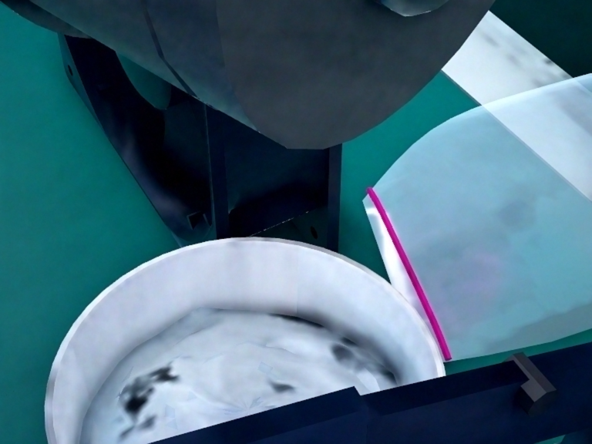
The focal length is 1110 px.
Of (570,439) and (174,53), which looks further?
(570,439)

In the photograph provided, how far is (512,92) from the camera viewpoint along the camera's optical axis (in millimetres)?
387

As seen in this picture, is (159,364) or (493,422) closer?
(493,422)

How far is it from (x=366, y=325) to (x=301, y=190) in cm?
6.0

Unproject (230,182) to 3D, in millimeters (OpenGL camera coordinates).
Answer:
(-17, 10, -290)

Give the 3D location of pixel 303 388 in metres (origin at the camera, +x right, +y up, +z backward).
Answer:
(0.002, -0.040, -0.266)

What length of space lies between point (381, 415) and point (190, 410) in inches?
5.55

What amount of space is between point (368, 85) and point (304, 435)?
0.043 metres

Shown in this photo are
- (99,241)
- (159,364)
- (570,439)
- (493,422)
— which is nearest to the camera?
(493,422)

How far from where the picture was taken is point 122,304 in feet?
0.876

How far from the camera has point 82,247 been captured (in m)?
0.341

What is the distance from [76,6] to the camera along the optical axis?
4.45 inches

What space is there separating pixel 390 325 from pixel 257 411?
0.128 ft

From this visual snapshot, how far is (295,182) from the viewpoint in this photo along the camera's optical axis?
0.316 meters

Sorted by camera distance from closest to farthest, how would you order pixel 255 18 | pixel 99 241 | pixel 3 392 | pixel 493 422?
pixel 255 18
pixel 493 422
pixel 3 392
pixel 99 241

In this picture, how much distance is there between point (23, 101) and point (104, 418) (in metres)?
0.162

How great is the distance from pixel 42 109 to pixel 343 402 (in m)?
0.294

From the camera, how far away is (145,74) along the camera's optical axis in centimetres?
31.7

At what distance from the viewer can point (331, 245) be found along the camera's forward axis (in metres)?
0.329

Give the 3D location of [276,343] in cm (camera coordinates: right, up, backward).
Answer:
(-0.5, -3.0, -27.8)

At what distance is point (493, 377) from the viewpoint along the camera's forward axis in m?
0.122

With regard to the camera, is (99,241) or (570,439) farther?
(99,241)

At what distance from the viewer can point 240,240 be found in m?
0.273
